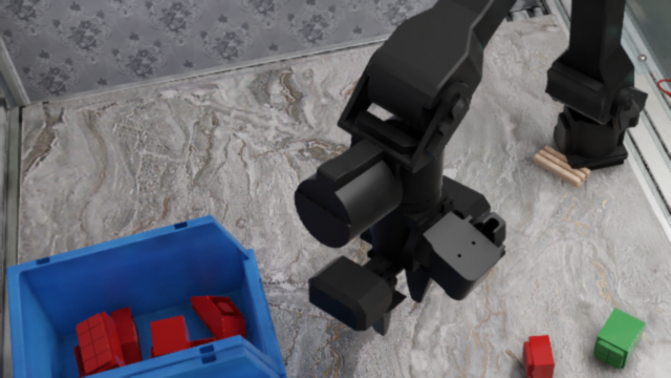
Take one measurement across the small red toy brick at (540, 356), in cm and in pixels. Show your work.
Physical size ≈ 2.9 cm
Edge pixels: (523, 358), (552, 355)
Apparent size = √((552 - 523)² + (358 - 355)²) = 29 px
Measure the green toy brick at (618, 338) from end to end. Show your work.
Physical size ≈ 5.1 cm
Edge pixels: (606, 363), (630, 315)
Apparent size = √((630 - 606)² + (363 - 315)²) = 54 px
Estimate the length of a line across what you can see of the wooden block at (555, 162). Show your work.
Physical size ≈ 6.0 cm
Edge pixels: (538, 152), (584, 179)
Apparent size = √((584 - 538)² + (179 - 152)²) = 53 px
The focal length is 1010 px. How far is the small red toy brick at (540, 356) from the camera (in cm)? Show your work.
Distance from the camera = focal length × physical size / apparent size = 1010 × 2.9 / 29 = 101.0 cm
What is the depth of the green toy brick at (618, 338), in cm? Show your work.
Distance from the camera = focal length × physical size / apparent size = 1010 × 5.1 / 54 = 95.4 cm
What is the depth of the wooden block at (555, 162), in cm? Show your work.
Distance from the camera = focal length × physical size / apparent size = 1010 × 6.0 / 53 = 114.3 cm
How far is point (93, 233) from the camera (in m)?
1.123
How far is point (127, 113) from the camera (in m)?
1.239
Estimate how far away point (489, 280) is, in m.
1.040
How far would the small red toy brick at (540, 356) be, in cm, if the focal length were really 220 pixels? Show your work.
Distance from the camera = focal length × physical size / apparent size = 220 × 2.9 / 29 = 22.0 cm
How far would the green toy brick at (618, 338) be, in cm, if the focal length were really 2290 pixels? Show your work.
Distance from the camera = focal length × physical size / apparent size = 2290 × 5.1 / 54 = 216.3 cm
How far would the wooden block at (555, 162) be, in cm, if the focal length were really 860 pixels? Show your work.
Distance from the camera = focal length × physical size / apparent size = 860 × 6.0 / 53 = 97.4 cm
